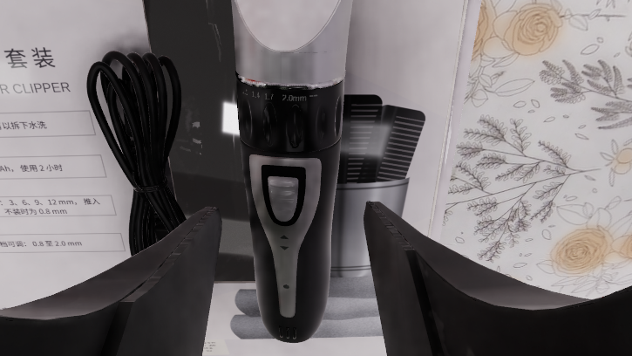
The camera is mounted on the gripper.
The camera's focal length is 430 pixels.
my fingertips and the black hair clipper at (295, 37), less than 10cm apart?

Yes.

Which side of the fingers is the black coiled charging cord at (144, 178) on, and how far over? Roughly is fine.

Left 6cm.

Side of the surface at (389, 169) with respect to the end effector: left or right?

Right.

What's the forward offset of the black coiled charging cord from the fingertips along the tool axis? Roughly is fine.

Approximately 2cm.

